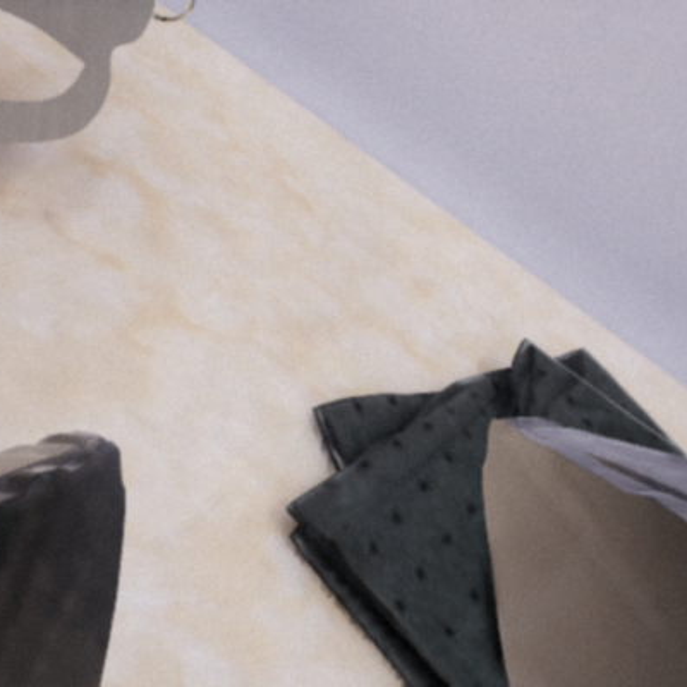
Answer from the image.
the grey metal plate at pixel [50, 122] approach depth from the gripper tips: 0.263 metres
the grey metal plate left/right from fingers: Left: 0.091 metres
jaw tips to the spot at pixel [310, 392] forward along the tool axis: 0.244 metres
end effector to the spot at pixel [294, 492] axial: 0.189 metres
